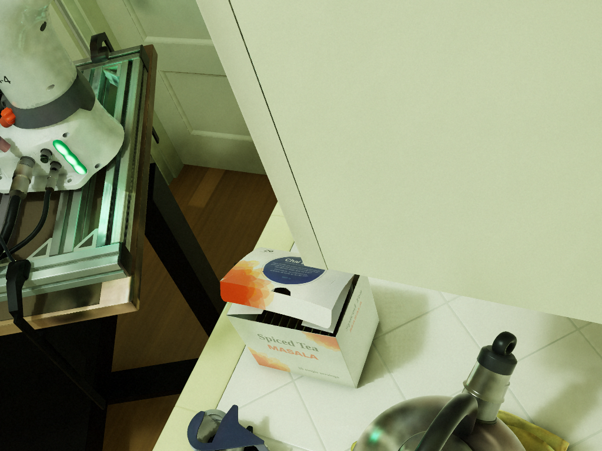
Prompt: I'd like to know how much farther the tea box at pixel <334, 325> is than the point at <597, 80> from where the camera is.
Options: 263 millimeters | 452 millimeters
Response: 452 millimeters

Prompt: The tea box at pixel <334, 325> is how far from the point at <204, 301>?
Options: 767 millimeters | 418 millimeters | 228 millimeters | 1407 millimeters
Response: 767 millimeters

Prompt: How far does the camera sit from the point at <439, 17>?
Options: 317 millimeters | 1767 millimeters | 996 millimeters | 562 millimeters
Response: 317 millimeters

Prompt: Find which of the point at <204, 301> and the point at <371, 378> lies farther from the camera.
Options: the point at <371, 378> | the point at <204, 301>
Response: the point at <204, 301>

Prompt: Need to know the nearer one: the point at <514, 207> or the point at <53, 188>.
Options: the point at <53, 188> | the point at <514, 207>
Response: the point at <514, 207>

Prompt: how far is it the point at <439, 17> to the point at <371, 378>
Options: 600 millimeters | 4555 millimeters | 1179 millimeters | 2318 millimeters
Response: 600 millimeters

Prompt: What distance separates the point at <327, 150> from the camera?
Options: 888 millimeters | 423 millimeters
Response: 423 millimeters

